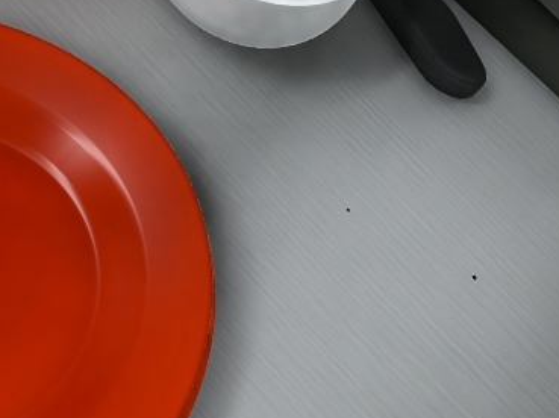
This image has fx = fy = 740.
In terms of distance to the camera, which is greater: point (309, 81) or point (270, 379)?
point (309, 81)
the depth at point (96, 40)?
0.415 m
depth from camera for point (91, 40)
0.414 m
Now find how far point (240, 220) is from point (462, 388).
0.149 m
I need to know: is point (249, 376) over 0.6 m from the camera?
nope
